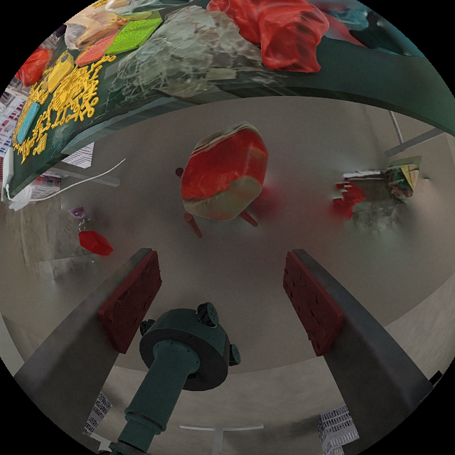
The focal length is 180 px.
**Question:** Tell me the sideways distance I'd have to cover to line up with the red stool at (234, 179). Report lengths in millimeters. Return JSON. Use signs: + is right.
**Answer:** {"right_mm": 20}

**Question:** How much farther forward along the approach axis is the red stool at (234, 179) than the fingertips, in millimeters? Return JSON.
**Answer:** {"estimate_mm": 283}

**Question:** In the direction the fingers point, how far is point (196, 155) ahead of the jaws, in millimeters? Return JSON.
**Answer:** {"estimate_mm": 385}

